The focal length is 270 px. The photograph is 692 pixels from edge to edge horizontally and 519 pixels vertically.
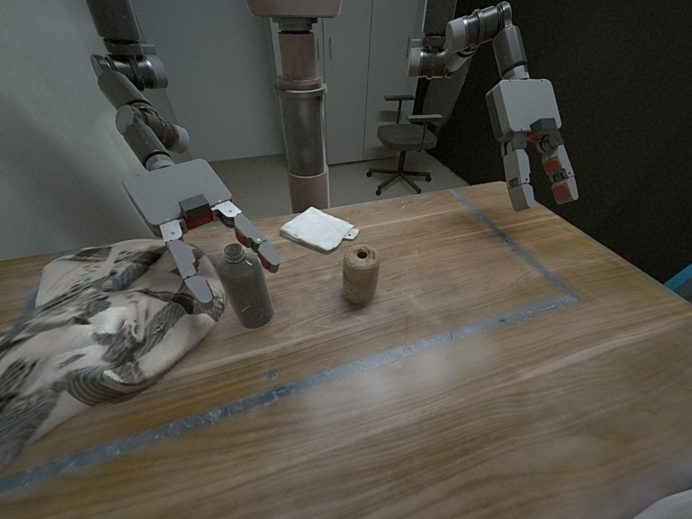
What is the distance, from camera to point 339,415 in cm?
39.7

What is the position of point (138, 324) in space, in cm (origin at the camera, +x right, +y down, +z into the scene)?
(-34.9, 11.0, 45.9)

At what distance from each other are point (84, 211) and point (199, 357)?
3.448 feet

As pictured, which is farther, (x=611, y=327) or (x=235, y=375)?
(x=611, y=327)

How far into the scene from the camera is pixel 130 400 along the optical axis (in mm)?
407

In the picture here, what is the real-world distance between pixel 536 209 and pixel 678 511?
710 millimetres

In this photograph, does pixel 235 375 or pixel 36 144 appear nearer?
pixel 235 375

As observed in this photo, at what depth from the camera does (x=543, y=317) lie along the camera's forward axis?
527 millimetres

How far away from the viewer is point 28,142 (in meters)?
0.875

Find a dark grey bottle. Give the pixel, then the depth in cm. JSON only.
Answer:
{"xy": [253, 294], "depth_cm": 43.7}

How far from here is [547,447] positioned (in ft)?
1.221

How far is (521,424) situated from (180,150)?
84.3 cm

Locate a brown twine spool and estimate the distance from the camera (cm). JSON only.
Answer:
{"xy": [363, 278], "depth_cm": 48.9}

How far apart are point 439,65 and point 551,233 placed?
57.7 cm

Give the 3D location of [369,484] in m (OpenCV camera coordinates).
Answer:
(0.030, 0.280, 0.341)

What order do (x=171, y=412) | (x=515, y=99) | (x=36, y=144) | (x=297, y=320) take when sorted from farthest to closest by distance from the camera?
(x=36, y=144), (x=515, y=99), (x=297, y=320), (x=171, y=412)

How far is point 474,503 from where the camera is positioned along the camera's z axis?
12.96 inches

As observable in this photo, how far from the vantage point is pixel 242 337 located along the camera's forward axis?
48.5 cm

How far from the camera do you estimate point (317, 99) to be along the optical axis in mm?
836

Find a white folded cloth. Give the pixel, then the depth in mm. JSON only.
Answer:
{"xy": [324, 238], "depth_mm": 669}
